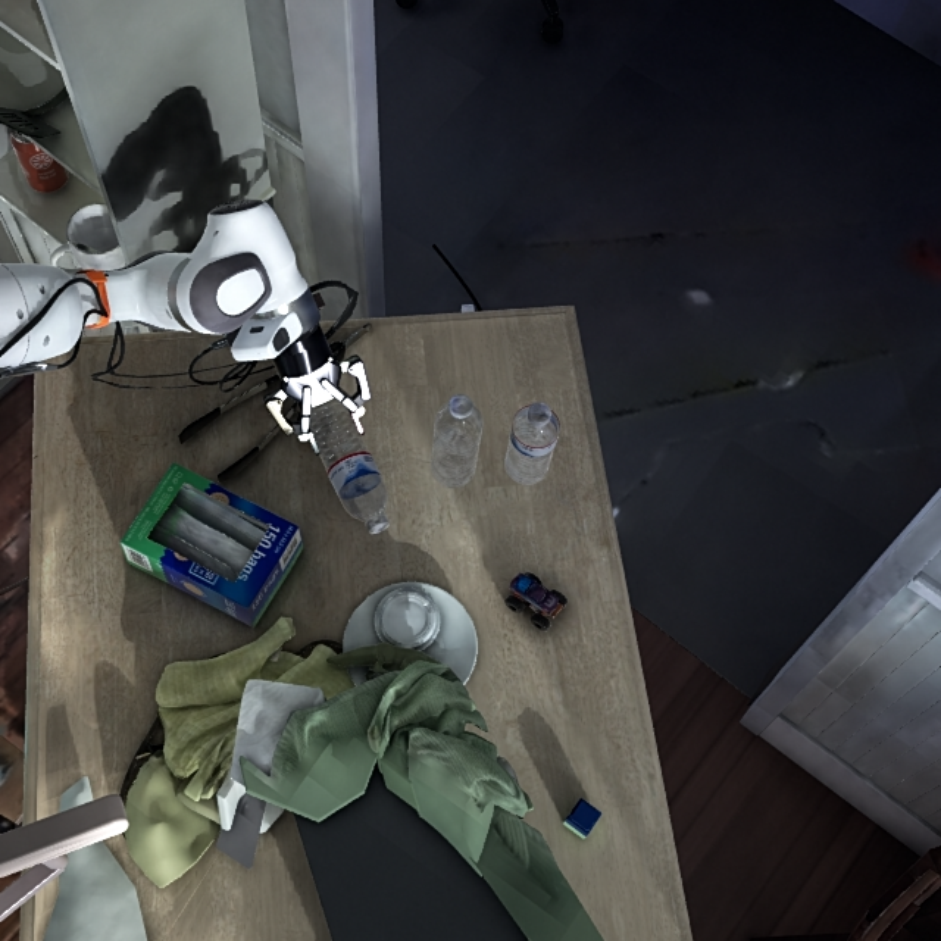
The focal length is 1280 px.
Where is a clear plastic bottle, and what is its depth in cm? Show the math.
Location: (333, 433)
Edge pixels: (326, 471), (368, 452)
Size in pixels = sqrt((368 - 326)^2 + (471 - 452)^2) = 46 px
Actual size: about 6.1 cm
Distance = focal length * actual size / size in pixels = 1280 * 6.1 / 46 = 169.7 cm
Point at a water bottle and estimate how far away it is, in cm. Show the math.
Location: (525, 435)
Edge pixels: (508, 439), (552, 452)
Size in pixels = sqrt((552 - 508)^2 + (452 - 439)^2) = 46 px
Actual size: about 6.1 cm
Distance = focal length * actual size / size in pixels = 1280 * 6.1 / 46 = 169.7 cm
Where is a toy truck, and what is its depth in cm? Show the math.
Location: (552, 603)
Edge pixels: (510, 584), (555, 615)
Size in pixels = sqrt((555 - 510)^2 + (615 - 584)^2) = 55 px
Actual size: about 7.2 cm
Distance = focal length * actual size / size in pixels = 1280 * 7.2 / 55 = 167.6 cm
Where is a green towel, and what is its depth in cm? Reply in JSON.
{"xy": [396, 719], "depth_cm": 142.3}
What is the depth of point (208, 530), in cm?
167.2
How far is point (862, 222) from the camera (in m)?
3.148
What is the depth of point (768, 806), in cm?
254.7
